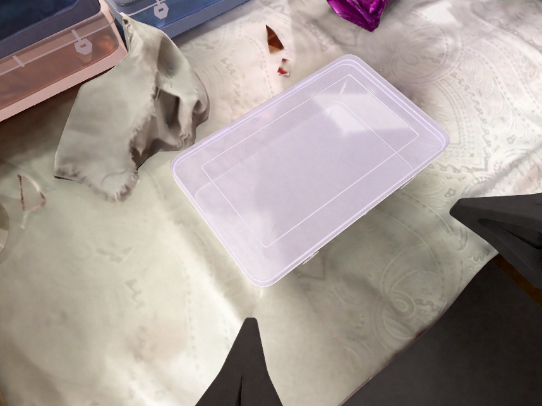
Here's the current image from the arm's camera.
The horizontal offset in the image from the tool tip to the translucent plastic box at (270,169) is 0.3 inches right.
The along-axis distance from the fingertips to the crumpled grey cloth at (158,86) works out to 5.2 inches.
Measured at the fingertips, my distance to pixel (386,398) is 13.6 inches.
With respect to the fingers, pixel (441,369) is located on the right.
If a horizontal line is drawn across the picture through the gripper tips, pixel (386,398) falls below it.
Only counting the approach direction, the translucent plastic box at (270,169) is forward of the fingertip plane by 3.2 inches.
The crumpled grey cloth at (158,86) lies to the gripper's left.
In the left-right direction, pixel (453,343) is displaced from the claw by 10.9 inches right.
